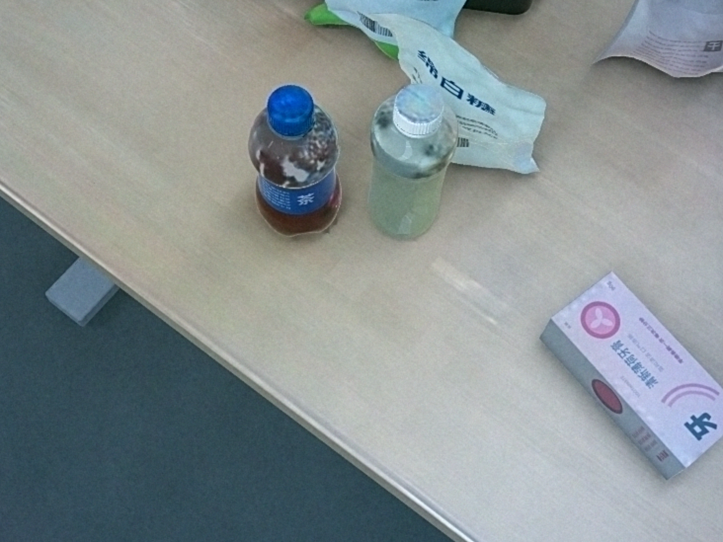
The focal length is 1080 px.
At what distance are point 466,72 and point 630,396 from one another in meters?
0.24

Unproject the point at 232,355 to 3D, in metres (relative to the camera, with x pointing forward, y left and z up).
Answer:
(0.784, 0.094, -0.062)

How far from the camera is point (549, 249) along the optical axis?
2.709 ft

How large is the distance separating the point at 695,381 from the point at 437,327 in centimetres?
18.5

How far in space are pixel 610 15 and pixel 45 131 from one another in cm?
47.5

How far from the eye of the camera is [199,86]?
87.1cm

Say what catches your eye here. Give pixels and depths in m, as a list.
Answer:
- dark drink bottle (280,162): 0.710 m

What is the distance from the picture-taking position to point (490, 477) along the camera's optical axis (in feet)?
2.48

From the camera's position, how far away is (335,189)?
78.8 centimetres

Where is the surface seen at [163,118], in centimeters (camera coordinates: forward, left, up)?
(85.9, 15.8, 12.1)

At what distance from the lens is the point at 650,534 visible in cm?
74.5

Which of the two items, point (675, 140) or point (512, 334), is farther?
point (675, 140)

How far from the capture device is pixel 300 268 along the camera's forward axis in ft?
2.67

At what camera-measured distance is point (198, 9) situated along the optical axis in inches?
35.44

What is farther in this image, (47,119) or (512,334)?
(47,119)

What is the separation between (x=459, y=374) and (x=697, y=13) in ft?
1.05

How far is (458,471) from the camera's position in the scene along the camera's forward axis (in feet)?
2.48
